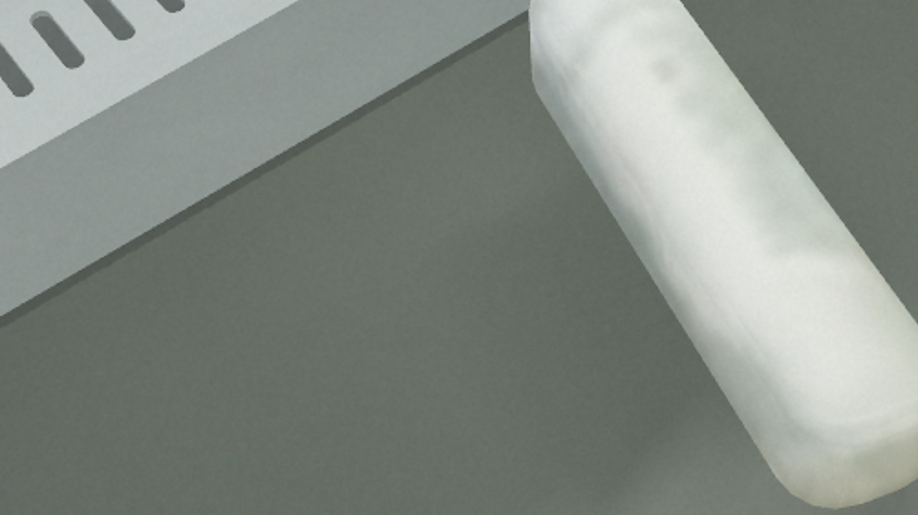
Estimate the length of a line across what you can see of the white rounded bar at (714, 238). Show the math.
True size ≈ 2.7 cm
Edge pixels: (652, 277), (810, 179)
Size in pixels = sqrt((810 - 652)^2 + (277 - 179)^2) = 186 px
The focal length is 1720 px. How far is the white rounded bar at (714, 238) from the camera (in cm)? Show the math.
Distance = focal length * true size / size in pixels = 1720 * 2.7 / 186 = 25.0 cm
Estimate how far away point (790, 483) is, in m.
0.232
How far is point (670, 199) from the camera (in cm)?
24.3
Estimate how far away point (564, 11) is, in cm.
26.7
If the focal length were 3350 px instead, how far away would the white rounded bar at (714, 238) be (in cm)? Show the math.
Distance = focal length * true size / size in pixels = 3350 * 2.7 / 186 = 48.6 cm
